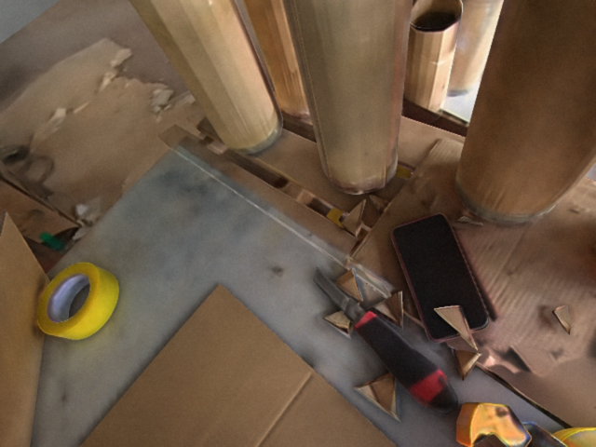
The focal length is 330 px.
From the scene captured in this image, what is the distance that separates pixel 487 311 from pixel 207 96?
509mm

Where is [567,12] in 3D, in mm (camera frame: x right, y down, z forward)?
(183, -143, 225)

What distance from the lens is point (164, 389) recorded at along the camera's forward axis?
466 millimetres

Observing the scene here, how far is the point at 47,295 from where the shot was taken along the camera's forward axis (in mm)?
570

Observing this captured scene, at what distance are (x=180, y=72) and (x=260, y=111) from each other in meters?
0.141

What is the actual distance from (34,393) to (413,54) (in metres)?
0.995

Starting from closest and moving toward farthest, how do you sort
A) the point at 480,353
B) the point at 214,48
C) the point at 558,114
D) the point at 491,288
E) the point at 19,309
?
the point at 558,114 < the point at 480,353 < the point at 491,288 < the point at 214,48 < the point at 19,309

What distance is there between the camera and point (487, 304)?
1.343ft

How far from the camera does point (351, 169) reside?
1.558 feet

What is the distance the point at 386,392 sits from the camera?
385 millimetres

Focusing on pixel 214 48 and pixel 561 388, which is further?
pixel 214 48

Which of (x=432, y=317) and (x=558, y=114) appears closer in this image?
(x=558, y=114)

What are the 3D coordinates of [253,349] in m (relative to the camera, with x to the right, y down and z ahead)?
(-0.061, 0.174, 0.458)

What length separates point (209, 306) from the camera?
0.510 metres

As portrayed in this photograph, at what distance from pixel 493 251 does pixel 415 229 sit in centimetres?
10.1

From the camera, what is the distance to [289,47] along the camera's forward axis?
0.528 m

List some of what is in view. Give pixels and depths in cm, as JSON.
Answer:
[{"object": "small cardboard triangle scrap", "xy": [374, 388], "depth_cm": 39.0}, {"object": "brown tube", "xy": [371, 55], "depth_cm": 31.0}, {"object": "black phone", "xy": [440, 277], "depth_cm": 42.2}, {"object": "yellow tape roll", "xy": [91, 274], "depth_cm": 56.4}]

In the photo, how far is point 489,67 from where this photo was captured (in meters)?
0.316
